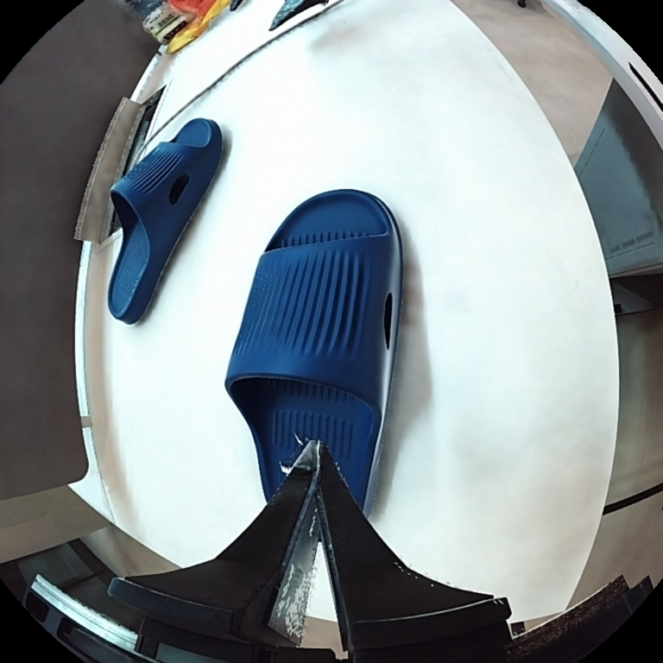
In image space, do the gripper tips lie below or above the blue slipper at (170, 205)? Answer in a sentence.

The gripper tips appear below the blue slipper at (170, 205) in the picture.

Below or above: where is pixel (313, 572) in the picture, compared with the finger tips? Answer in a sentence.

In the picture, pixel (313, 572) is below the finger tips.

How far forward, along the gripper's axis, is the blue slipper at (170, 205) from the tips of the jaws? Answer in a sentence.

Looking down the gripper's axis, the fingertips are behind the blue slipper at (170, 205) by 20.5 cm.

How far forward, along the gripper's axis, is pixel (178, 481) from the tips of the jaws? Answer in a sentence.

Looking down the gripper's axis, the fingertips are behind pixel (178, 481) by 10.8 cm.

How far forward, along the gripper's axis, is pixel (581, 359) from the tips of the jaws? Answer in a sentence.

Looking down the gripper's axis, the fingertips are behind pixel (581, 359) by 5.6 cm.

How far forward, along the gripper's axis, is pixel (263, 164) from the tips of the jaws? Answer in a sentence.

Looking down the gripper's axis, the fingertips are behind pixel (263, 164) by 22.4 cm.

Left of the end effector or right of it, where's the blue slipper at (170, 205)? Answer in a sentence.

To reach the blue slipper at (170, 205), the hand has to go left.

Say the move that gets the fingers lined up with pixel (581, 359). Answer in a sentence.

The alignment correction needed for pixel (581, 359) in the gripper frame is 19.1 cm to the right and 0.4 cm up.

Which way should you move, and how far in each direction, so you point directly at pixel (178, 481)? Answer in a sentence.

In the plane at right angles to the fingers, the tool must move to align with pixel (178, 481) by 17.8 cm to the left and 18.8 cm down.

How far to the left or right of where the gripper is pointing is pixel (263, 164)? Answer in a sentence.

The left-right offset of pixel (263, 164) with respect to the end effector is 6.5 cm to the left.

